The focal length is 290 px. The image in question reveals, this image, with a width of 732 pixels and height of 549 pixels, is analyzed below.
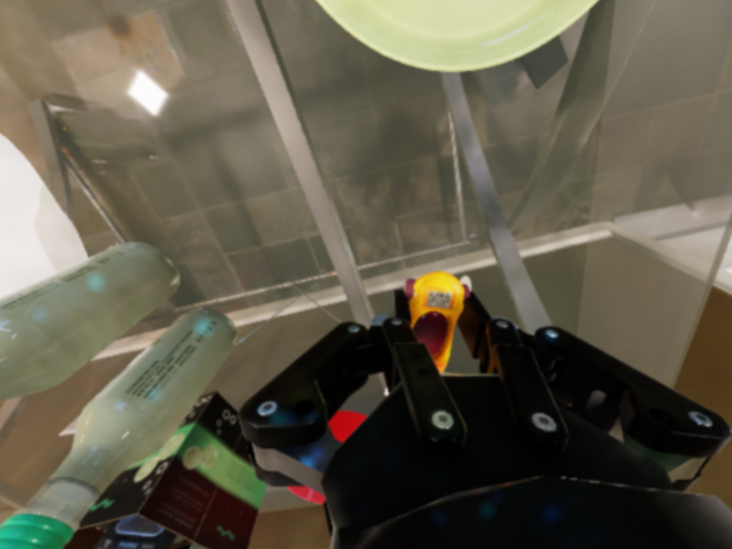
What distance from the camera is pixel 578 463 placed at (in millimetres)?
60

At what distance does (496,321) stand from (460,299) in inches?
1.25

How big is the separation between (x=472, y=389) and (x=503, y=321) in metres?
0.045

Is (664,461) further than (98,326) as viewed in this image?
No

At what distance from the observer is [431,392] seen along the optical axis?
76 millimetres

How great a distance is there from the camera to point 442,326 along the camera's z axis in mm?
157

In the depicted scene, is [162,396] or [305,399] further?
[162,396]

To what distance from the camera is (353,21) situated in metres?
0.156

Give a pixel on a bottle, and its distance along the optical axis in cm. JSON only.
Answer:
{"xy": [13, 336], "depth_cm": 14.2}

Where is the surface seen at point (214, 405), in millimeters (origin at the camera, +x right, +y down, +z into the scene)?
(-149, 137, 292)

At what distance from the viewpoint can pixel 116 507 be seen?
0.713ft

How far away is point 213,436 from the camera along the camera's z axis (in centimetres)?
27.6

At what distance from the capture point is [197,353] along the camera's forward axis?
21.3cm

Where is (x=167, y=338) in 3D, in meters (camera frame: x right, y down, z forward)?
(-0.139, 0.050, 0.214)

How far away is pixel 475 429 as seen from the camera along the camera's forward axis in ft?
0.232

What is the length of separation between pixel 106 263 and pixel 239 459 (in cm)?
22.1

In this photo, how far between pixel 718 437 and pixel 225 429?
347 mm

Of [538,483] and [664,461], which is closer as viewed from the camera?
[538,483]
